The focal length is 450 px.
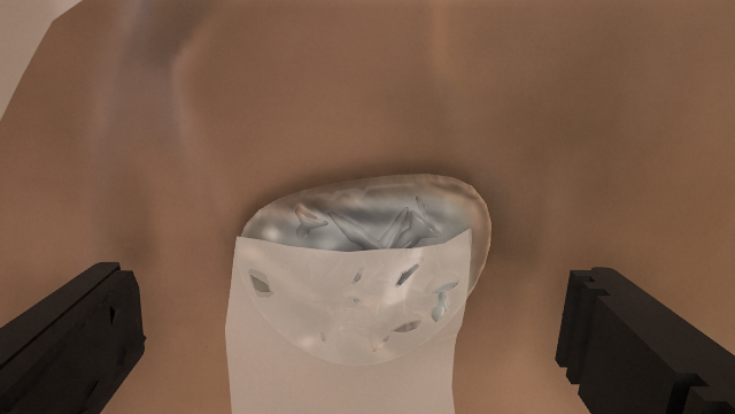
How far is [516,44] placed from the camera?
7.6 centimetres

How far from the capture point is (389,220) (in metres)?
0.075

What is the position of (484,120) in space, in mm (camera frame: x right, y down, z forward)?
(21, -15, 80)

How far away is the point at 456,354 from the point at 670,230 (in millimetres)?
48

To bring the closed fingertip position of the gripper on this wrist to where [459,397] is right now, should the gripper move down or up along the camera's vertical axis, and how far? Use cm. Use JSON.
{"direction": "down", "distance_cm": 2.4}

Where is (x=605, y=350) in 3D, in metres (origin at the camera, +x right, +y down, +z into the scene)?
(0.031, 0.019, 0.059)

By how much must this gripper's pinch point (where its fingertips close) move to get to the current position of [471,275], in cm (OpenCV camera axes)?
(2.0, -0.5, 0.9)

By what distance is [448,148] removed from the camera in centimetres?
8.1

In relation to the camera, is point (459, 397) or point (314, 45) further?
point (459, 397)

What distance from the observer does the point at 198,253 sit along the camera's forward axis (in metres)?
0.086

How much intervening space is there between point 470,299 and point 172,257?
0.192 ft

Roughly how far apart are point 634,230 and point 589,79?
3.1 centimetres

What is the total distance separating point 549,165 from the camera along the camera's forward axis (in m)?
0.082

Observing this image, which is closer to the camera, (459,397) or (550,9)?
(550,9)

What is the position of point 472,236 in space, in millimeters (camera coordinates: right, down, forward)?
(18, 5, 77)

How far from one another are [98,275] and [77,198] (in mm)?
26

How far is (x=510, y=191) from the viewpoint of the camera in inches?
3.29

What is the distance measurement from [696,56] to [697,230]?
0.107 ft

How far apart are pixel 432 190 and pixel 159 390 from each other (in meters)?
0.072

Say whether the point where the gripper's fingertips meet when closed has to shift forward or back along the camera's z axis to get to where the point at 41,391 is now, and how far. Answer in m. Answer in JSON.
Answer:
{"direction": "back", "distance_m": 0.023}

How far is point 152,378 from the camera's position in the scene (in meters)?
0.094

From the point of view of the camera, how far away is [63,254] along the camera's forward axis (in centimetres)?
8.6

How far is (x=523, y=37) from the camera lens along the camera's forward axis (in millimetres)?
76

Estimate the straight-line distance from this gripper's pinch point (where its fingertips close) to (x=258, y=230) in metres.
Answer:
0.023
